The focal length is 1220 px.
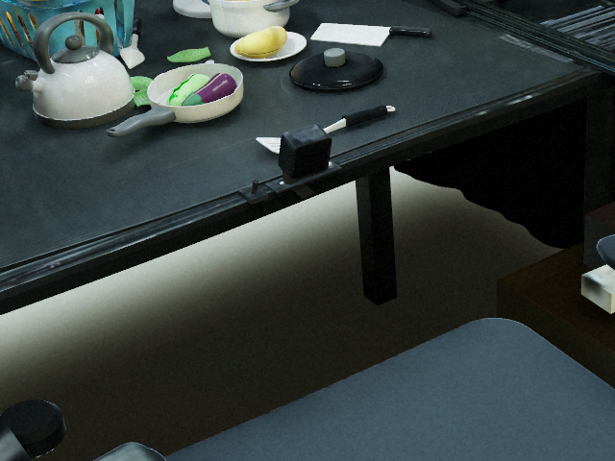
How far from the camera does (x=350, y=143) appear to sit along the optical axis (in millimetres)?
1359

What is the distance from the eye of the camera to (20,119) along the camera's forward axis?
1495 mm

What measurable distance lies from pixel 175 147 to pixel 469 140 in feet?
2.978

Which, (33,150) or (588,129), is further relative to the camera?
(588,129)

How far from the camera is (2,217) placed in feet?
4.195

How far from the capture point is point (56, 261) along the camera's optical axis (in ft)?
3.910

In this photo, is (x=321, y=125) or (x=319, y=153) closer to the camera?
(x=319, y=153)

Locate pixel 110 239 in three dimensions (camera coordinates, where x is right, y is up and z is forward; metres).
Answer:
(-0.197, -0.009, 1.221)

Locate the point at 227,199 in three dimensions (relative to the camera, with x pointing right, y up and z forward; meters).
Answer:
(-0.084, 0.033, 1.273)

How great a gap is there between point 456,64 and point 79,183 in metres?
0.502

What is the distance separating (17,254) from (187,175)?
0.697 feet

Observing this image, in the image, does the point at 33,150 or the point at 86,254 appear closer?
the point at 86,254

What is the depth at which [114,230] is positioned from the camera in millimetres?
1234

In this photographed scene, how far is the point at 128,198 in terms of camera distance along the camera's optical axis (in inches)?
50.86

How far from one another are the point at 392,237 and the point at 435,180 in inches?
6.18

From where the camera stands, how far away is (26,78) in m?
1.435

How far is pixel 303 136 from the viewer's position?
1270mm

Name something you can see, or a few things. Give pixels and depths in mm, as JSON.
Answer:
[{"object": "white pan", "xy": [159, 90], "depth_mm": 1490}, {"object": "toy banana", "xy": [268, 41], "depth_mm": 1560}, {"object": "toy spoon", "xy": [136, 56], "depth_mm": 1619}, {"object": "black round lid", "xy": [324, 70], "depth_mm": 1506}, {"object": "toy cleaver", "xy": [338, 33], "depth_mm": 1641}, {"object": "white toy slotted spatula", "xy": [381, 110], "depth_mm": 1403}]
